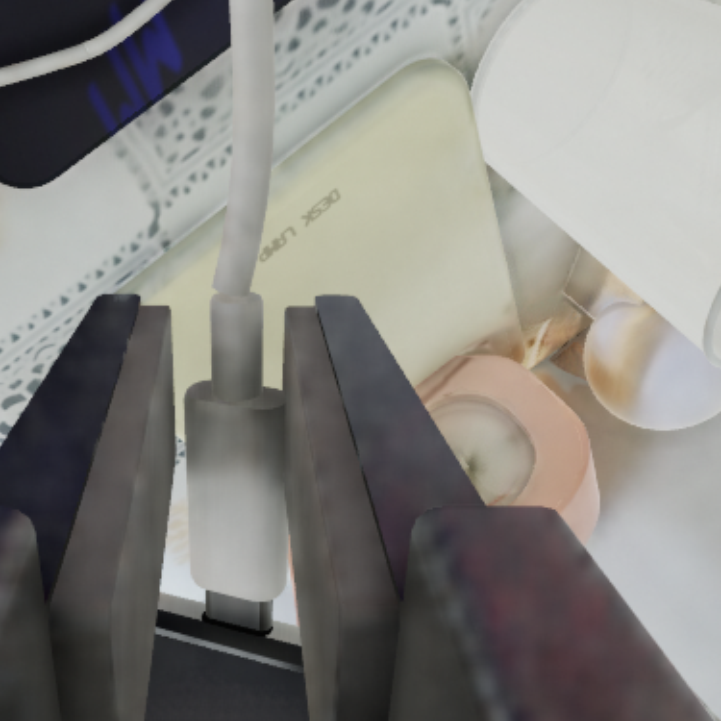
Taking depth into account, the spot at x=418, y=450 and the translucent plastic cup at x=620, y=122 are 22.0 cm apart.
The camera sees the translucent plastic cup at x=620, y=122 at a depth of 25.1 cm.
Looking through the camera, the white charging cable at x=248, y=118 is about 7.3 cm away.
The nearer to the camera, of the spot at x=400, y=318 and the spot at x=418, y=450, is the spot at x=418, y=450.
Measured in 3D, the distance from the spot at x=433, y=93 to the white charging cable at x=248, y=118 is 21.6 cm.
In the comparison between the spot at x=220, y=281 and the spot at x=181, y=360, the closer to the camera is the spot at x=220, y=281.
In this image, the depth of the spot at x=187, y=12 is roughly 21.9 cm.
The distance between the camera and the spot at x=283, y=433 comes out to 8.2 cm.
